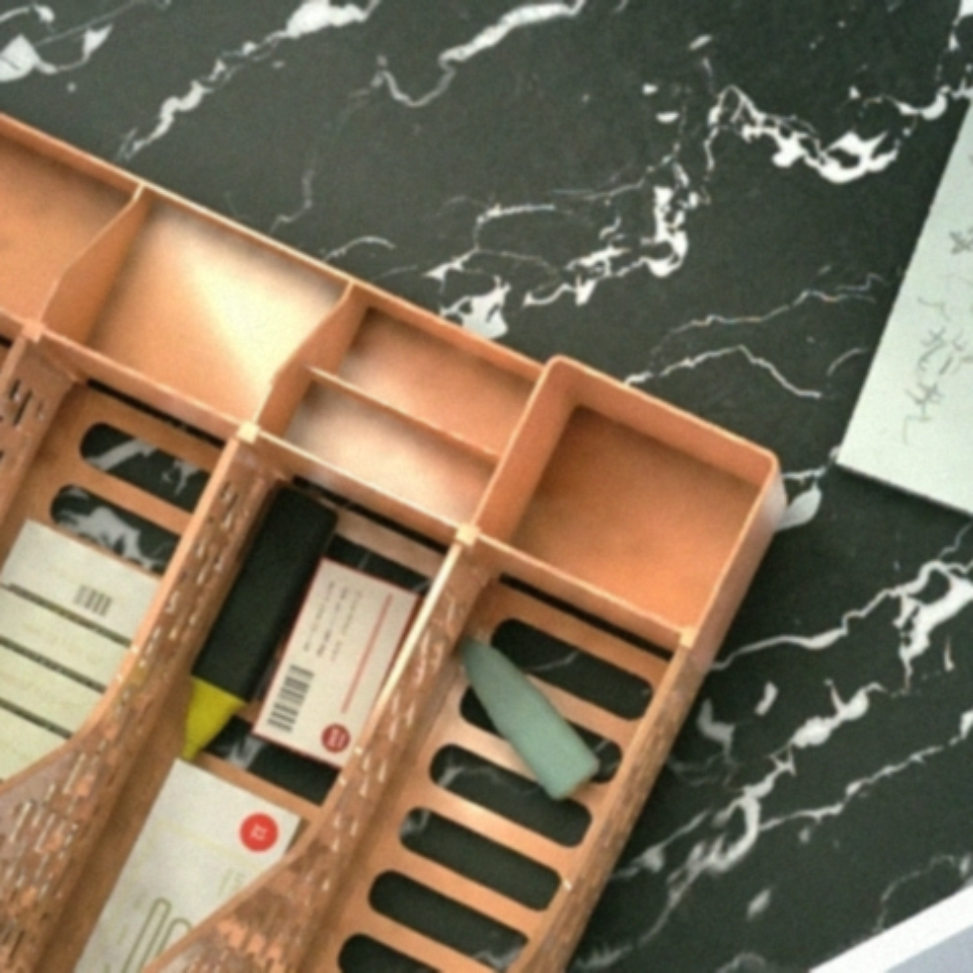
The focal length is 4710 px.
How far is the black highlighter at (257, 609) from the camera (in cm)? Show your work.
Real size: about 9.9 cm
Edge pixels: (186, 758), (311, 498)
Apparent size = sqrt((311 - 186)^2 + (758 - 498)^2) = 288 px
Distance from the camera = focal length * real size / apparent size = 4710 * 9.9 / 288 = 161.9 cm
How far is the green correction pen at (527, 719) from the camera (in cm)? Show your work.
Real size: about 6.5 cm
Edge pixels: (464, 640), (580, 786)
Apparent size = sqrt((580 - 464)^2 + (786 - 640)^2) = 186 px
Distance from the camera = focal length * real size / apparent size = 4710 * 6.5 / 186 = 164.6 cm
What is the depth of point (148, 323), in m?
1.64
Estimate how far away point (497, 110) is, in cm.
165.7
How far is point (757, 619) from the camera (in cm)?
162.3
